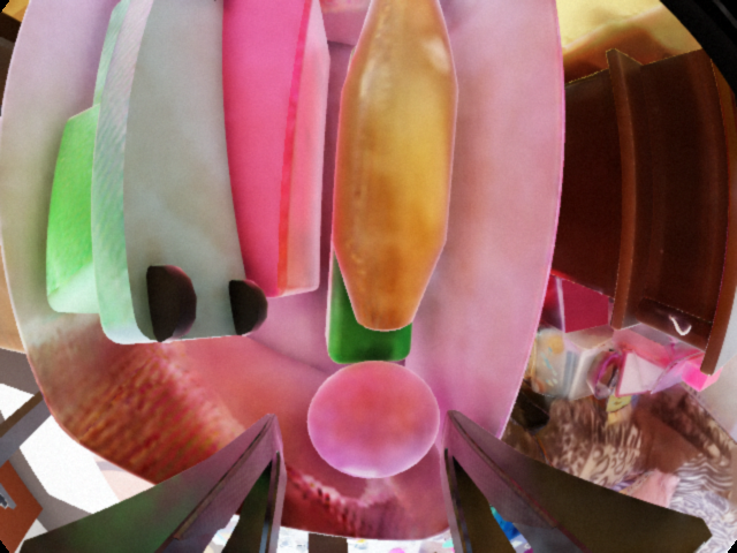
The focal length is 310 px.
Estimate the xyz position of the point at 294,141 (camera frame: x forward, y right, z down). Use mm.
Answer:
(84, -22, -40)

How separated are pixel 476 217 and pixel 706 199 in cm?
35.5

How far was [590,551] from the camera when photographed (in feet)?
0.074

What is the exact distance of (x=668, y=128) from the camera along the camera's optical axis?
0.720ft

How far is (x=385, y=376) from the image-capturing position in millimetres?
105

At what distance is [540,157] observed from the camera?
6.3cm

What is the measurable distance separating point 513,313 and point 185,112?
0.324ft

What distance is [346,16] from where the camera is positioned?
0.102m

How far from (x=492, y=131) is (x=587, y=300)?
749 mm

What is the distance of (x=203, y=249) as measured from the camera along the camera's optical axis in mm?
65

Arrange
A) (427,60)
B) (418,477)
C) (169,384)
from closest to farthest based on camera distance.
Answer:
(427,60) < (169,384) < (418,477)

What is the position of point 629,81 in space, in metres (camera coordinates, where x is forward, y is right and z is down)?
(0.234, 0.322, -0.241)

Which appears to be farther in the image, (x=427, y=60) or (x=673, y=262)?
(x=673, y=262)

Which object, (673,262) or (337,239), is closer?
(337,239)

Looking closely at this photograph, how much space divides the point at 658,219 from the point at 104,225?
0.472 m

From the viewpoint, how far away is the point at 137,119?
45 millimetres

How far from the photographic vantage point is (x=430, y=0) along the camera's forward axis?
0.226 feet
